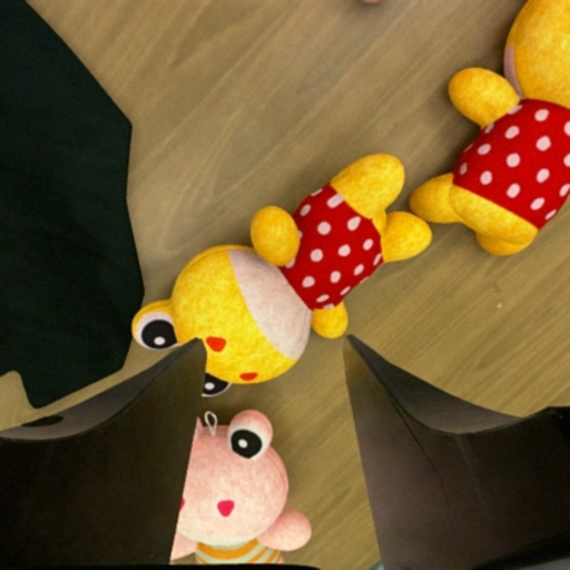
From the surface at [42, 298], how far is the yellow stuffed toy at [251, 303]?
Options: 7 inches | 11 inches
7 inches

Determine whether the surface at [143, 184] or the yellow stuffed toy at [251, 303] is closer to the camera.
Options: the surface at [143, 184] | the yellow stuffed toy at [251, 303]
the yellow stuffed toy at [251, 303]

The surface at [88, 562] is how far from the camera?
Options: 2 inches | 3 inches
3 inches

Would you say the surface at [432, 98] sits under 16 inches away from the camera?
Options: Yes | No
Yes

what is distance between the surface at [88, 562] and the surface at [143, 184]
Options: 22 inches | 5 inches | 10 inches
10 inches

From the camera, how far is the surface at [76, 98]?
Options: 10 inches | 6 inches | 18 inches
10 inches

Which is farther away in this picture, the surface at [440, 92] or the surface at [330, 492]?
Options: the surface at [440, 92] | the surface at [330, 492]
the surface at [330, 492]

